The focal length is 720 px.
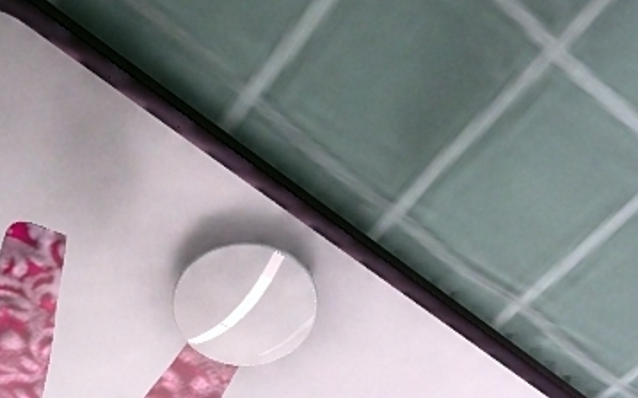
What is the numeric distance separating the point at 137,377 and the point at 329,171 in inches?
2.58

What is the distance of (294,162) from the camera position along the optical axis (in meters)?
0.145

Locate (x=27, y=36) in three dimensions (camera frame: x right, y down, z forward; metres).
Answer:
(-0.050, -0.028, 0.122)

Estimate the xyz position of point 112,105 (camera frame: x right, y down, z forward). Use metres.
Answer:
(-0.037, -0.017, 0.129)

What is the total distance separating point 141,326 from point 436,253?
66mm

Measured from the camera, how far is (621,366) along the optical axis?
0.578 feet

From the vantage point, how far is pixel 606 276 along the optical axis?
163mm

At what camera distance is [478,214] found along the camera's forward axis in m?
0.153

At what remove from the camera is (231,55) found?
13.3cm

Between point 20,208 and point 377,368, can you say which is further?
point 377,368

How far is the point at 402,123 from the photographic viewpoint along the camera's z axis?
0.142 m

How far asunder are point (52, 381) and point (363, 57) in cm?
10.0

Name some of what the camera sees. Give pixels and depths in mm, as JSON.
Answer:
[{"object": "round white disc", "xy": [233, 295], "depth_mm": 136}, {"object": "mottled pink strip", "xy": [32, 274], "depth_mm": 145}]

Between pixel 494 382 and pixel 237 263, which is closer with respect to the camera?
pixel 237 263

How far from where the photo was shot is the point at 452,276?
16.0 cm

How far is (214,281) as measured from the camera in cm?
13.6

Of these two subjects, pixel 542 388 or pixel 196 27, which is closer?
pixel 196 27

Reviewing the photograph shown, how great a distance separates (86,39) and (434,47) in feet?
0.204
